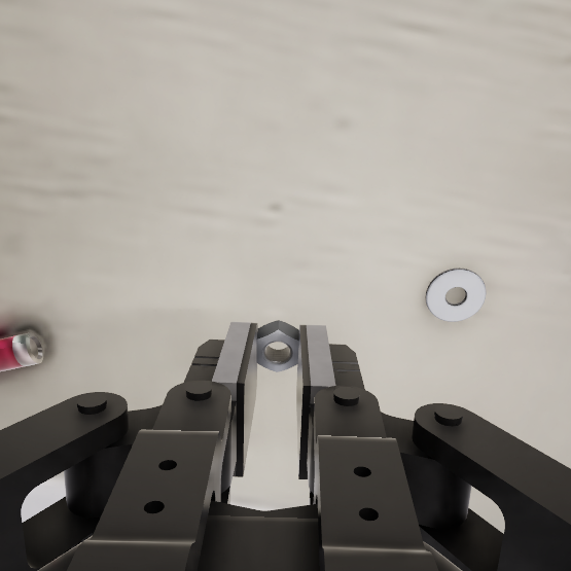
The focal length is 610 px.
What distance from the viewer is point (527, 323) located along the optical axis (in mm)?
212

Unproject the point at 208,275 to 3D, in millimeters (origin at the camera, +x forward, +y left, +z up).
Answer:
(208, 26, 3)

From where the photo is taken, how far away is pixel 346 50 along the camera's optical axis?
17.3 cm

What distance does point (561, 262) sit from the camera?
201mm

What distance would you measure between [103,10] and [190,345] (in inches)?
4.34

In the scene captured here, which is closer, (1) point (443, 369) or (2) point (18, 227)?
(2) point (18, 227)

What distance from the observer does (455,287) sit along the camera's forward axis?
0.678ft

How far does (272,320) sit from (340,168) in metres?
0.059

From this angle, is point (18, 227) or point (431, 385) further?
point (431, 385)

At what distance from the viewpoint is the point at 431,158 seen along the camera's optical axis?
7.34 inches

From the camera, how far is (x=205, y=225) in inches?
7.84

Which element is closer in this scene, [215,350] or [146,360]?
[215,350]

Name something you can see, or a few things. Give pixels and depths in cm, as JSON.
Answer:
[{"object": "red cylinder", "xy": [0, 360], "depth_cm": 21.4}, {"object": "loose washer", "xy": [471, 300], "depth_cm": 20.6}]

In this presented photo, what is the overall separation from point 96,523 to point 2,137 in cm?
12.8

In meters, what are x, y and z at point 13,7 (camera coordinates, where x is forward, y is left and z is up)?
(0.171, 0.074, 0.076)

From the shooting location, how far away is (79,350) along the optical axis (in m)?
0.224

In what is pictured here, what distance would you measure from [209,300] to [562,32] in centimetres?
13.5

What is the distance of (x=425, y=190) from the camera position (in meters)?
0.191
